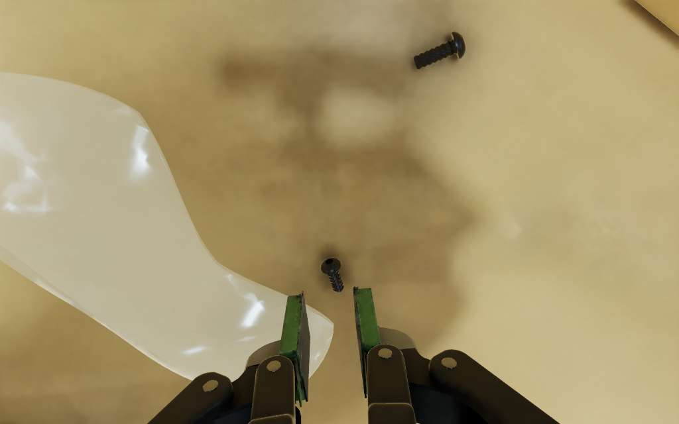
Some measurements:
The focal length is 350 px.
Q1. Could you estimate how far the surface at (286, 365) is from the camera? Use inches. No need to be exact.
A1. Around 4 inches

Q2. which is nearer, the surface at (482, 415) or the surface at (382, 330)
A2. The surface at (482, 415)

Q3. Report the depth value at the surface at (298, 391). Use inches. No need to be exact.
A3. Around 5 inches

